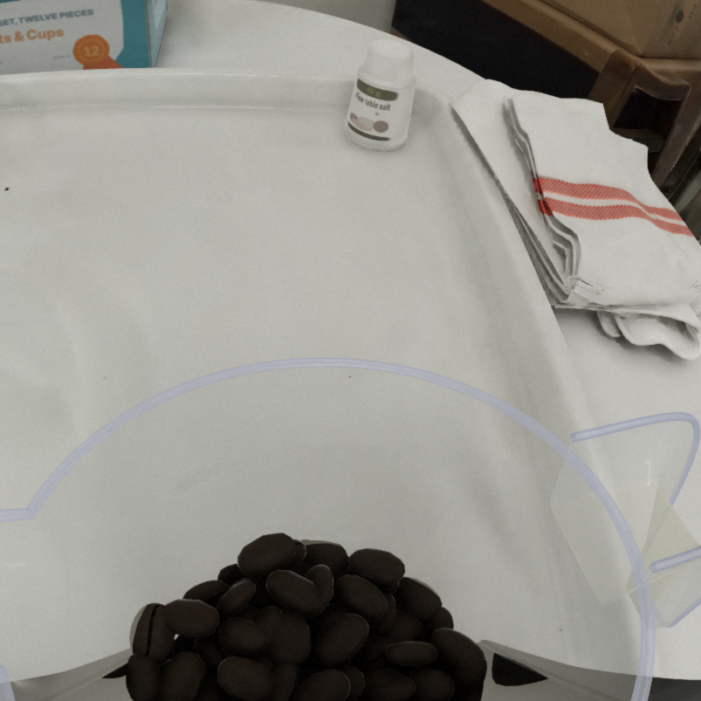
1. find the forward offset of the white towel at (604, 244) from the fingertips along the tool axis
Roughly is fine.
18 centimetres
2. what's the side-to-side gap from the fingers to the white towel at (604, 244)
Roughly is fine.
16 centimetres to the right
